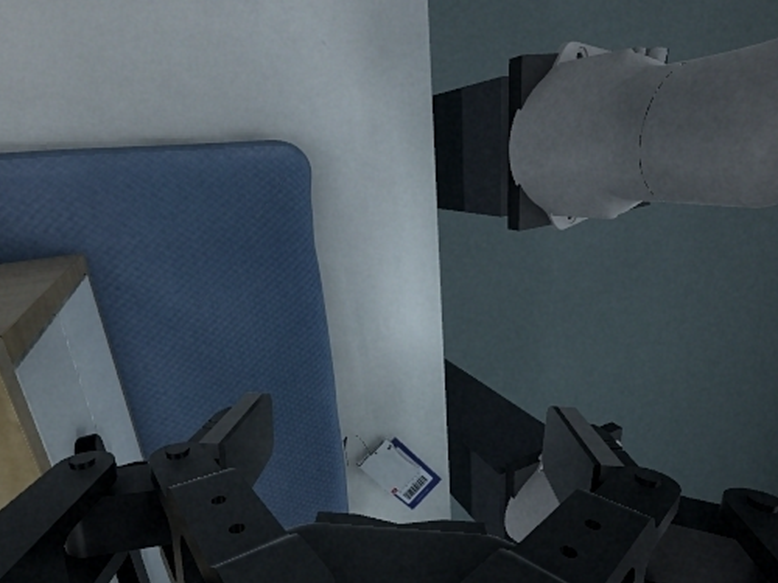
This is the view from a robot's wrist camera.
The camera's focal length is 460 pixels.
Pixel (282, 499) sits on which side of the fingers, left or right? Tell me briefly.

Left!

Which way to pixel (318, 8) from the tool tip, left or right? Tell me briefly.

Left, no doubt.

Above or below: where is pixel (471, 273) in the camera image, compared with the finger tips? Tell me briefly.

In the camera image, pixel (471, 273) is above the finger tips.

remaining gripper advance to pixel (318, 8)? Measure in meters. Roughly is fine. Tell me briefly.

Close to 0.30 meters.

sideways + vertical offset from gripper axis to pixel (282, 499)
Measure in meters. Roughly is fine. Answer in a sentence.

The gripper should go 0.13 meters left and 0.22 meters down.

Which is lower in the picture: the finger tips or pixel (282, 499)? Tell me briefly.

Pixel (282, 499) is lower in the picture.

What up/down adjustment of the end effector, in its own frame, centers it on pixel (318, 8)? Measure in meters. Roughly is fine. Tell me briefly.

About 0.23 meters up.

